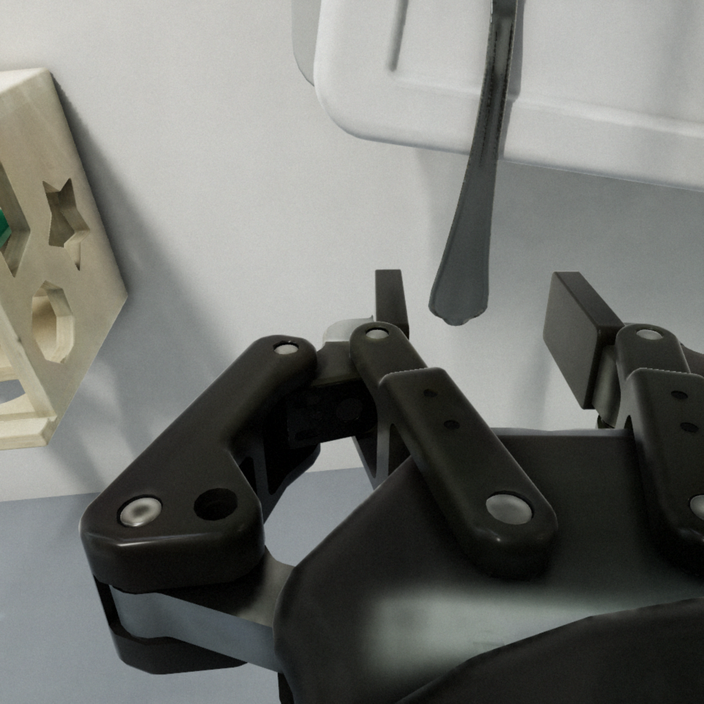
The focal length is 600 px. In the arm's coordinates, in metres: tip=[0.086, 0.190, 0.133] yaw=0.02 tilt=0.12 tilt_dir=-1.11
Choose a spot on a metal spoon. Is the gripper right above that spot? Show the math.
Metal spoon: at (451, 283)
Where the gripper would land: (398, 118)
Gap right in the picture ≈ 0.010 m
Gap up in the picture ≈ -0.037 m
Picture right, in the arm's axes = (cos(yaw), sin(yaw)) = (cos(0.02), sin(0.02)) = (1.000, 0.020)
Picture up, in the arm's axes = (-sin(yaw), cos(yaw)) = (-0.020, 1.000)
Move = gap right * picture right + gap up * picture up = 0.010 * (1.000, 0.020) + (-0.037) * (-0.020, 1.000) = (0.011, -0.037) m
Goal = tip + move = (0.086, 0.190) + (0.011, -0.037) = (0.097, 0.153) m
Distance to move = sqrt(0.011^2 + (-0.037)^2) = 0.039 m
Lined up (within 0.02 m)? 0.039 >= 0.02, so no
